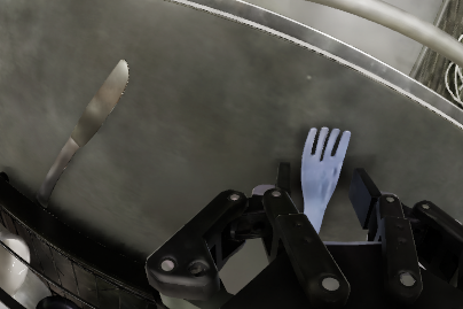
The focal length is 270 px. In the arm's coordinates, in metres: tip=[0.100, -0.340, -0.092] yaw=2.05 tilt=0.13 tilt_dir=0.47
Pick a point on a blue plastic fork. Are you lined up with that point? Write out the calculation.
Blue plastic fork: at (314, 182)
Spot straight below the gripper: (318, 172)
Offset right in the image ≈ -0.001 m
Offset up in the image ≈ -0.007 m
Image right, in the arm's axes = (cos(yaw), sin(yaw)) = (cos(2.05), sin(2.05)) = (-0.461, 0.887)
Image up, in the arm's axes = (-sin(yaw), cos(yaw)) = (-0.887, -0.461)
Move = offset right × image right + offset up × image up = -0.001 × (-0.461, 0.887) + (-0.007) × (-0.887, -0.461) = (0.007, 0.002) m
Goal = tip + move = (0.100, -0.340) + (0.007, 0.002) = (0.107, -0.338) m
Distance to move = √(0.007² + 0.002²) = 0.007 m
Lined up (within 0.02 m)? 0.007 < 0.02, so yes
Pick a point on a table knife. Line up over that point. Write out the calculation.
Table knife: at (77, 137)
Spot straight below the gripper: (318, 172)
Offset right in the image ≈ -0.185 m
Offset up in the image ≈ 0.009 m
Image right, in the arm's axes = (cos(yaw), sin(yaw)) = (cos(2.05), sin(2.05)) = (-0.461, 0.887)
Image up, in the arm's axes = (-sin(yaw), cos(yaw)) = (-0.887, -0.461)
Move = offset right × image right + offset up × image up = -0.185 × (-0.461, 0.887) + 0.009 × (-0.887, -0.461) = (0.077, -0.168) m
Goal = tip + move = (0.100, -0.340) + (0.077, -0.168) = (0.177, -0.508) m
Distance to move = √(0.077² + (-0.168)²) = 0.185 m
Lined up already (within 0.02 m)? 0.185 ≥ 0.02, so no
